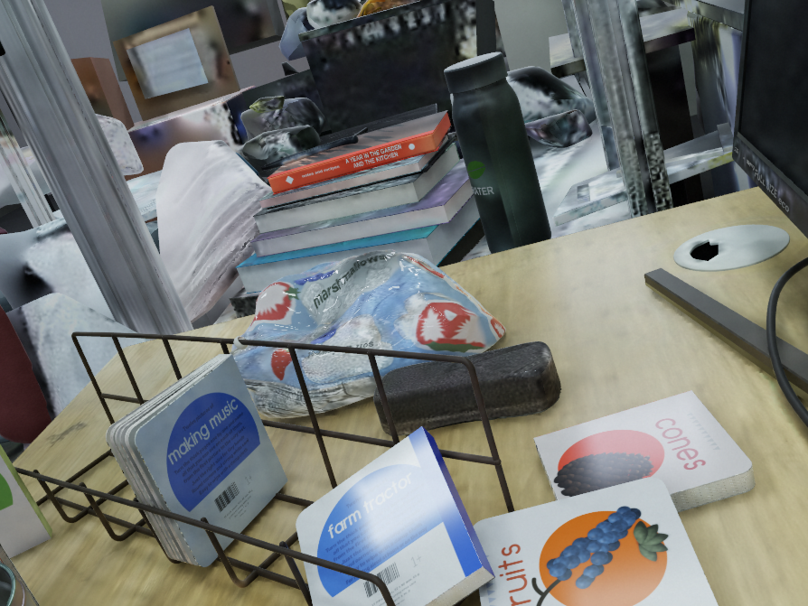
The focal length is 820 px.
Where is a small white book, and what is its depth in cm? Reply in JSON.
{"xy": [588, 583], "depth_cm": 37.1}
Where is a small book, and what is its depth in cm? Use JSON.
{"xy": [202, 426], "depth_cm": 49.6}
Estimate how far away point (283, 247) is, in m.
1.052
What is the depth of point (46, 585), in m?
0.540
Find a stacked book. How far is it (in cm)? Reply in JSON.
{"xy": [399, 219], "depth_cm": 97.7}
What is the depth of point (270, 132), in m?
1.475
